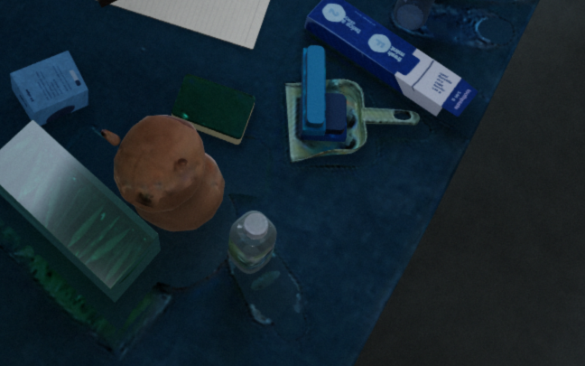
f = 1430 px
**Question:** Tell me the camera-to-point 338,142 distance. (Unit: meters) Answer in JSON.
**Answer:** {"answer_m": 2.16}

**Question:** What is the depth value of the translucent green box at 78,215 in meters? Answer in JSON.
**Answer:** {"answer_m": 1.97}

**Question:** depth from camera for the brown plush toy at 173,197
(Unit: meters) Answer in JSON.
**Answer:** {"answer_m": 1.96}

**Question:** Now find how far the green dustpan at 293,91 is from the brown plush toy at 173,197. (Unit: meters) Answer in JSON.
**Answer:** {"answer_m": 0.31}

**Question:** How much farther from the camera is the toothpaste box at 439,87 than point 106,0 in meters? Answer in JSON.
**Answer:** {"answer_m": 0.30}

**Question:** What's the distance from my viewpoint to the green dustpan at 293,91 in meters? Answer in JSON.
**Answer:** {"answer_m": 2.18}

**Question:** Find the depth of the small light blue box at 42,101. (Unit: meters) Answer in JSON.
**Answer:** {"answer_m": 2.07}

